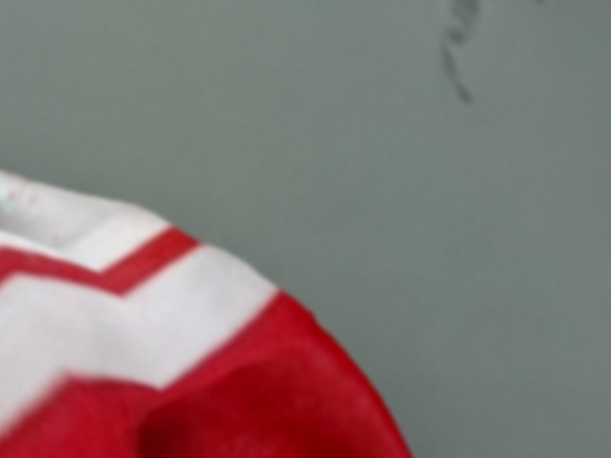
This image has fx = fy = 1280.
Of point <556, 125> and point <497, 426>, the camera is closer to point <497, 426>.
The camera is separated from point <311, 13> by 11.2 inches.
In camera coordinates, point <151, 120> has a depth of 9.9 inches.
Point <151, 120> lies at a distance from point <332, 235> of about 1.7 inches.
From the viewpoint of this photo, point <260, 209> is 10.0 inches away.
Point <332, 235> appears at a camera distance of 10.2 inches.
